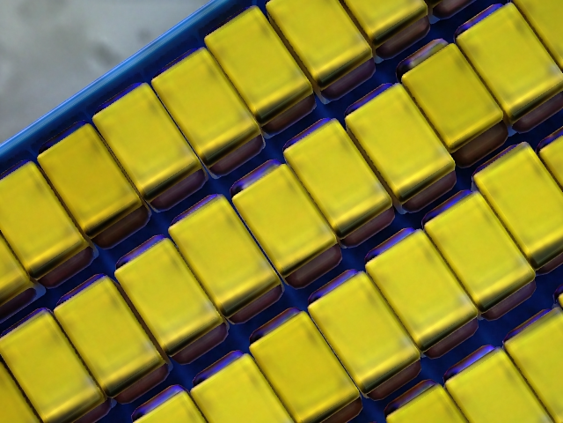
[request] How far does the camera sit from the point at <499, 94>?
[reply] Looks like 21.6 inches.
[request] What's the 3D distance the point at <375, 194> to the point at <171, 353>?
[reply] Looks like 2.7 inches.
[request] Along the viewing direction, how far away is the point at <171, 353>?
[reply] The camera is 21.4 inches from the point at <171, 353>.
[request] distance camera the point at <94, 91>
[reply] The camera is 21.8 inches from the point at <94, 91>.
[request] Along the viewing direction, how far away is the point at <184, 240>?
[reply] 21.6 inches from the camera.
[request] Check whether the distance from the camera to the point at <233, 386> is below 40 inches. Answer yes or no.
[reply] yes
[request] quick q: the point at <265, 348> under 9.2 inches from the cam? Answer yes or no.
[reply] no
